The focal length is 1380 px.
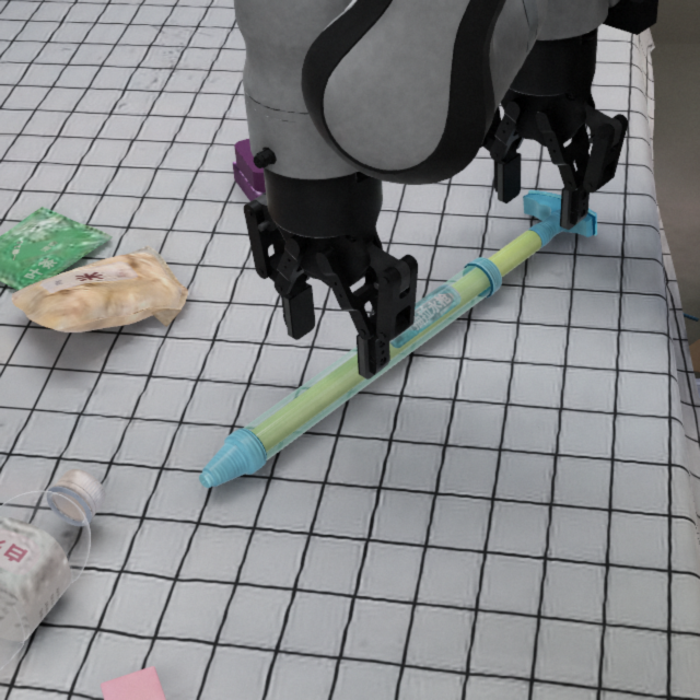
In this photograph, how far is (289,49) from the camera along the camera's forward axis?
2.551ft

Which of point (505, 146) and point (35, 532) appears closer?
point (35, 532)

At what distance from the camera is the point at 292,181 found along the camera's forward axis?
2.763 ft

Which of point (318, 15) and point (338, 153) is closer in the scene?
point (338, 153)

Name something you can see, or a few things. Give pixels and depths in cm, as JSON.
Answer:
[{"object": "tan snack bag", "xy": [50, 302], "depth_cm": 103.6}, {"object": "green tube toy", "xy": [252, 452], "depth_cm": 92.3}]

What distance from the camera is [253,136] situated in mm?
839

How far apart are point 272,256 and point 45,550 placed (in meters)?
0.266

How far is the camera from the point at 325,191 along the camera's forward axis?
0.843 m

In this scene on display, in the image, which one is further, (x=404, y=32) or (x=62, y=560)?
(x=62, y=560)

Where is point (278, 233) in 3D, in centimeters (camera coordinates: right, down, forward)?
(-5.0, -8.1, 95.5)

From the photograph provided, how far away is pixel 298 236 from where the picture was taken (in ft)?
2.969

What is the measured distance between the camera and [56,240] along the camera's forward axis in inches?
45.76

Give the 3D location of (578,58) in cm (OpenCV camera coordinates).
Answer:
(16.3, -20.8, 98.2)

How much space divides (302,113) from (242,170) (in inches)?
16.12

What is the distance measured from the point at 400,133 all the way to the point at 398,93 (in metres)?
0.021

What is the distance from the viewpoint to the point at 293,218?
0.861 metres

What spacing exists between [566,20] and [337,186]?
9.08 inches

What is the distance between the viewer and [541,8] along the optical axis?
767mm
